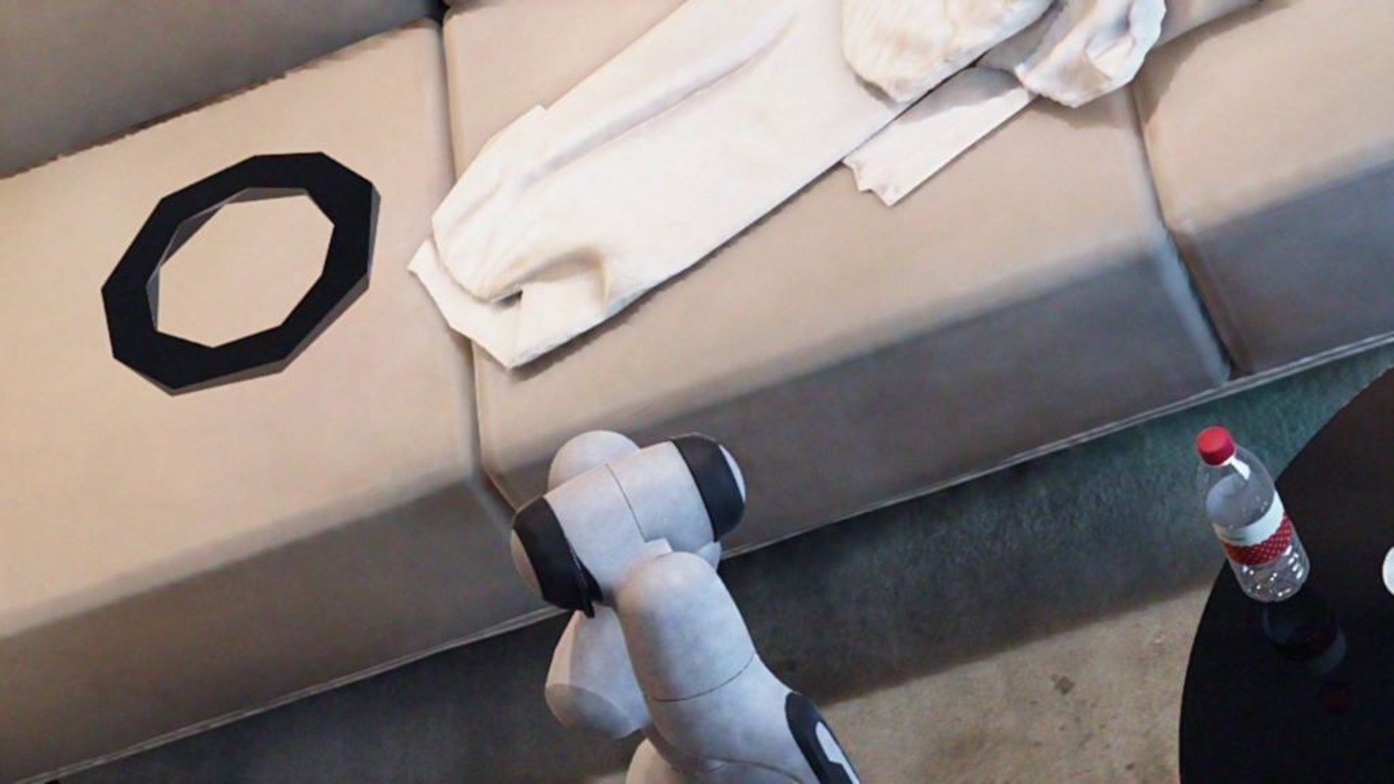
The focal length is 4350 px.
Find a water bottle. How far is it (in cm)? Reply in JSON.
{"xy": [1228, 494], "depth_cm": 378.9}
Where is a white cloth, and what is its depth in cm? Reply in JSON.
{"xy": [1050, 49], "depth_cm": 437.7}
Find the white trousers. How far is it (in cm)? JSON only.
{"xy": [648, 173], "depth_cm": 452.3}
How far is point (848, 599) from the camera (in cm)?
465.3
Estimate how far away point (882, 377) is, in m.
4.346
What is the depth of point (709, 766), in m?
4.369
